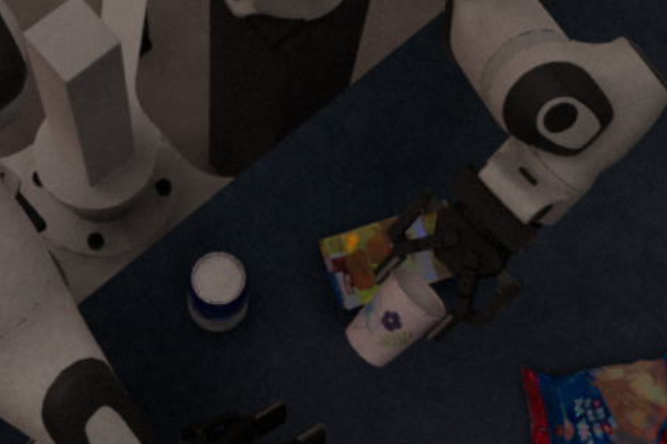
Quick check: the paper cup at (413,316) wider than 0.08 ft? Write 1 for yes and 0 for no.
1
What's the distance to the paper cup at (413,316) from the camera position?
In this image, the depth of the paper cup at (413,316) is roughly 4.7 ft.
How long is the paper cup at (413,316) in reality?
The actual length of the paper cup at (413,316) is close to 0.3 ft.
